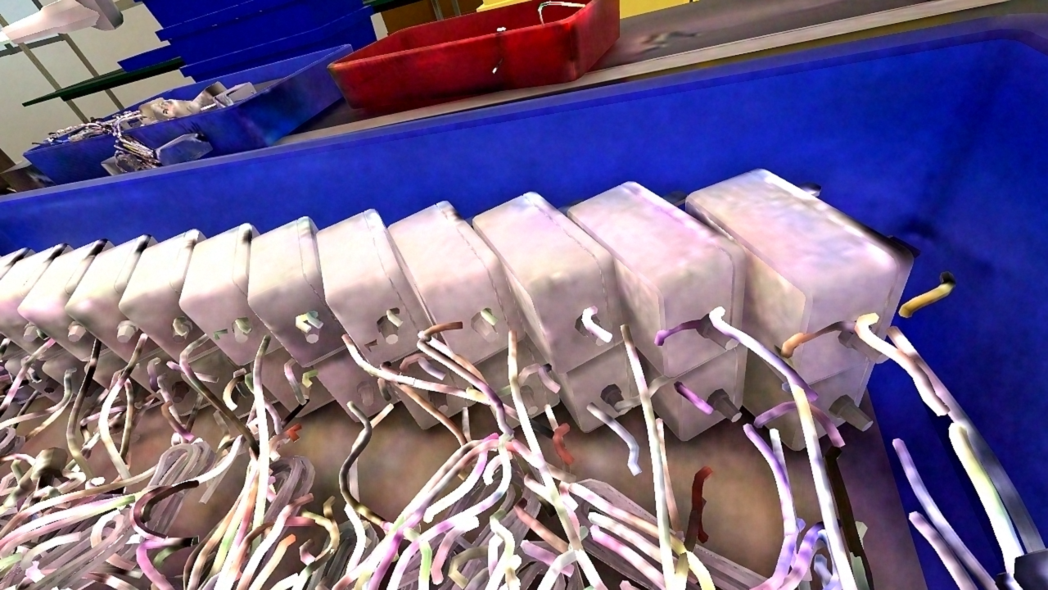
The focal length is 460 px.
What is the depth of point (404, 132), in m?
0.18
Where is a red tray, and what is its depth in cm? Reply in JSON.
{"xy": [490, 35], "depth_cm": 50.8}
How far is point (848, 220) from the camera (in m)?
0.11
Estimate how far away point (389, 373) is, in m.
0.15
